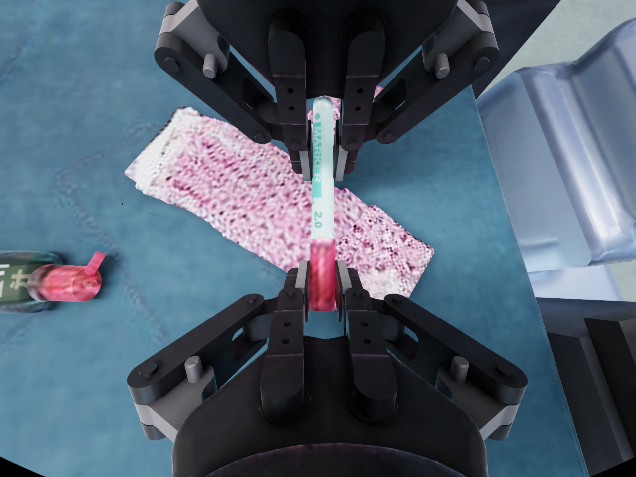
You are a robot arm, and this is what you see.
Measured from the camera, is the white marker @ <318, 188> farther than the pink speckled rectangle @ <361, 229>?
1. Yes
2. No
2.
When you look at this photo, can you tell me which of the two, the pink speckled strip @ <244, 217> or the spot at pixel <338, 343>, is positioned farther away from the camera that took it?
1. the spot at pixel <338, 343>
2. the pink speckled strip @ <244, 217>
2.
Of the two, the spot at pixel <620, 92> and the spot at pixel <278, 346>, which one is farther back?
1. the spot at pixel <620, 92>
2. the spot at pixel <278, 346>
1.
